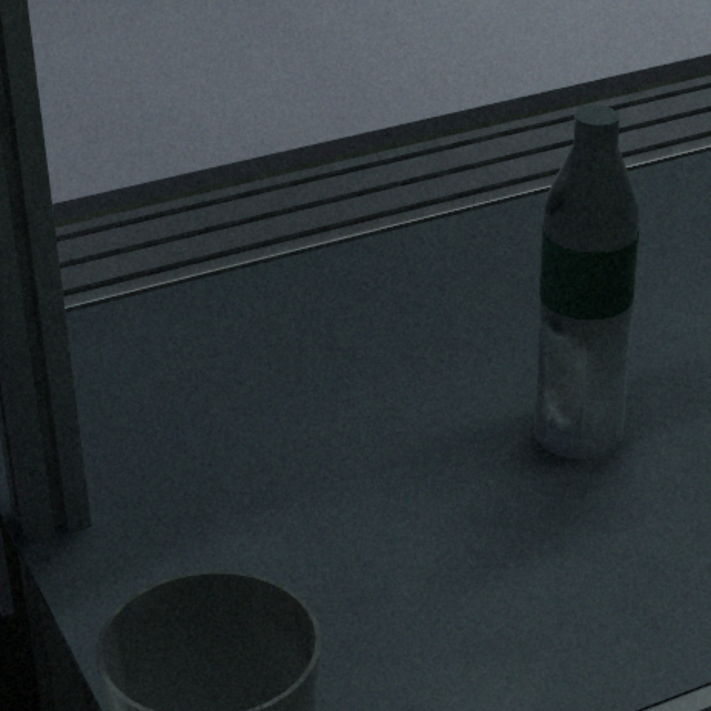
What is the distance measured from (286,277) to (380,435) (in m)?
0.16

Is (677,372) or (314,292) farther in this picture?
(314,292)

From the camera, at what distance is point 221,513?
871 mm

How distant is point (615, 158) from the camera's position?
32.49 inches

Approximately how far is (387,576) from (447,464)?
88 millimetres

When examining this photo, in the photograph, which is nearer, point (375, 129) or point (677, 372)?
point (677, 372)

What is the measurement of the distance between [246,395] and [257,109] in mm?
323

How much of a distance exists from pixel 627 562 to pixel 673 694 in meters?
0.09

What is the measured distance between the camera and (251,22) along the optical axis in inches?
52.66

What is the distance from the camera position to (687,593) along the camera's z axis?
81.7 cm

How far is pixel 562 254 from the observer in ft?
2.76

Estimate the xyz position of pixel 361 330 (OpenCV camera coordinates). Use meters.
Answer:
(0.003, -0.013, 1.001)

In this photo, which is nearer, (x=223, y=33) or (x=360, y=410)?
(x=360, y=410)

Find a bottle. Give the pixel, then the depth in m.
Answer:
[584, 261], 0.839 m

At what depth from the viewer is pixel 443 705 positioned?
2.503ft

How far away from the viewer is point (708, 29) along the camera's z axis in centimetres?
131.5

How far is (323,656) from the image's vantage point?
31.06 inches

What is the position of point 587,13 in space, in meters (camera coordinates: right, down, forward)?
(0.169, -0.249, 1.343)
